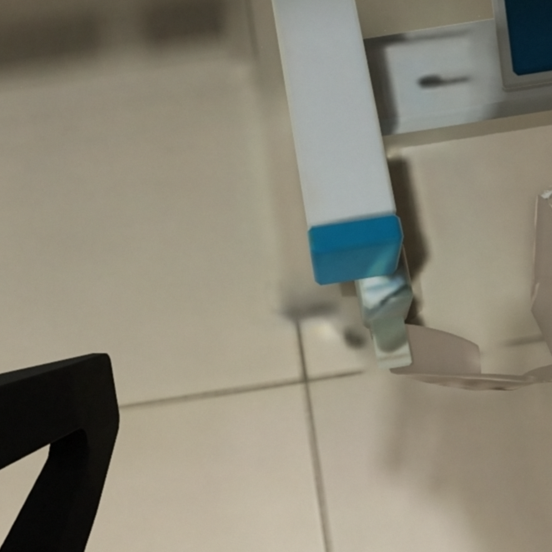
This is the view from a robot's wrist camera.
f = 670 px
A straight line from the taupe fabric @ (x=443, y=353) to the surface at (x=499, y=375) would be 0.066 m long.
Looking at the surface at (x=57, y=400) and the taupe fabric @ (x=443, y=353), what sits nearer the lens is the surface at (x=57, y=400).
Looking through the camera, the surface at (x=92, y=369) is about 0.106 m away.
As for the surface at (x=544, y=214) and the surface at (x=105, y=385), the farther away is the surface at (x=544, y=214).
